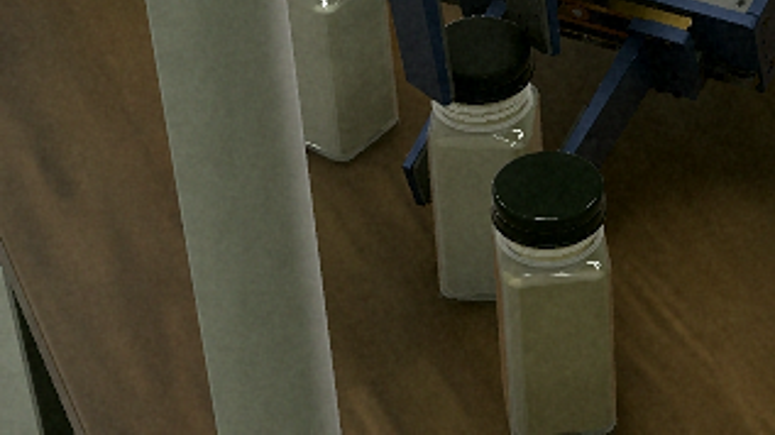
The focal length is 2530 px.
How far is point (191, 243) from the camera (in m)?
0.386
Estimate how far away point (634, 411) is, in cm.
95.4
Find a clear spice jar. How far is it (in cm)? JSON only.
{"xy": [551, 318], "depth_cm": 90.3}
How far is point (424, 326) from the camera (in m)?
0.994
